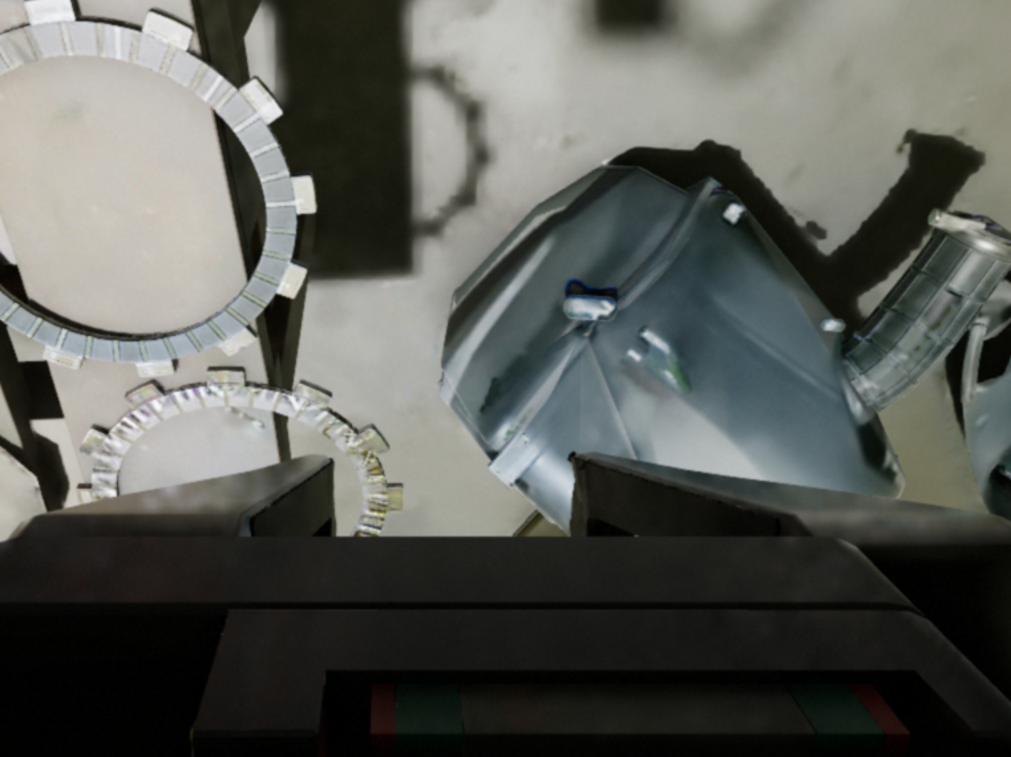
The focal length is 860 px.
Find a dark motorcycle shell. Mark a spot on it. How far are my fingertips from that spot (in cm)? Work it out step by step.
Where the fingertips would meet: pixel (453, 488), depth ≈ 14.4 cm
Dark motorcycle shell: pixel (593, 357), depth ≈ 51.1 cm
Ahead = object depth - fingertip depth = 51.1 - 14.4 = 36.7 cm
Right of the fingertips ≈ 11.0 cm
Down from the fingertips ≈ -1.1 cm
Total distance = √(ahead² + right² + down²) = √(36.7² + 11.0² + (-1.1)²) = 38.3 cm
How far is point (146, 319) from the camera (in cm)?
27.8
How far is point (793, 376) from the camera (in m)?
0.494
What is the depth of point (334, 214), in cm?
61.3
